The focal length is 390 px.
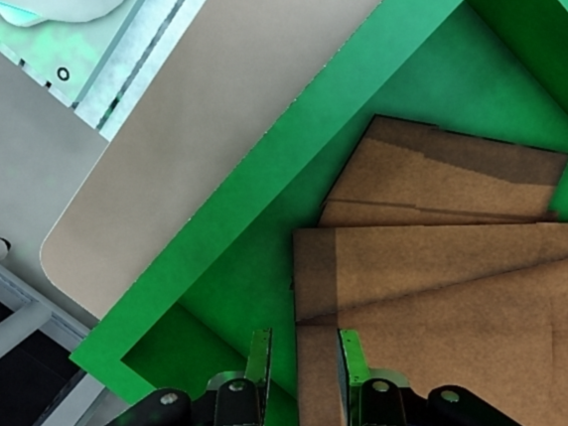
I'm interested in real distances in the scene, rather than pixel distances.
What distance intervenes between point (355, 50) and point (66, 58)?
1.076 ft

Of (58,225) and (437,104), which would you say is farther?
(58,225)

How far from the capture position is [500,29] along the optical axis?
7.58 inches

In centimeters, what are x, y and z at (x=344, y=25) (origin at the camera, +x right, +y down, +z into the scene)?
(3.4, -10.5, 21.6)

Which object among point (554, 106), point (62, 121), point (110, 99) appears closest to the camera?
point (554, 106)

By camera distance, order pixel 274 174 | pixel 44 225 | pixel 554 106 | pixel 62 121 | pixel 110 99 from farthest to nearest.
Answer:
pixel 44 225 → pixel 62 121 → pixel 110 99 → pixel 554 106 → pixel 274 174

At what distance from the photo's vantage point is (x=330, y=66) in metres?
0.155

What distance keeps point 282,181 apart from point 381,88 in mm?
92

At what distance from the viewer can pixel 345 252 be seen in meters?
0.236

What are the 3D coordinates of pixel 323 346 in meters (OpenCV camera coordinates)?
(0.025, 0.084, 0.241)

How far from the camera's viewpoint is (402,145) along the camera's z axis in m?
0.222

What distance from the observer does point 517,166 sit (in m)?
0.216

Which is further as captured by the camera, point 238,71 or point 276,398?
point 276,398

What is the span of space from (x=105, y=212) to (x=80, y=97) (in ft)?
0.579

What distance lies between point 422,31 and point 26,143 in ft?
4.591

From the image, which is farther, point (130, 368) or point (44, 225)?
point (44, 225)

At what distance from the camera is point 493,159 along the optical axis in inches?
8.55

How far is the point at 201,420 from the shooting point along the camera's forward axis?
4.25 inches

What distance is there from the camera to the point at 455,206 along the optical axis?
0.229 meters

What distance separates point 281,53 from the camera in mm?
225

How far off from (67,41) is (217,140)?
8.95 inches

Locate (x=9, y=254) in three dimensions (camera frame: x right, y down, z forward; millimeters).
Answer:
(-953, 145, 1384)

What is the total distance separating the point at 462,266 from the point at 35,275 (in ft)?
5.046
